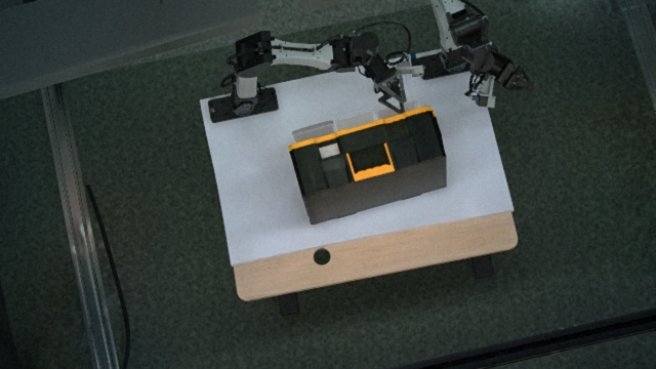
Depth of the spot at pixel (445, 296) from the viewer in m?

5.17

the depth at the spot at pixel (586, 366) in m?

5.08

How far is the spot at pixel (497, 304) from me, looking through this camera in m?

5.15

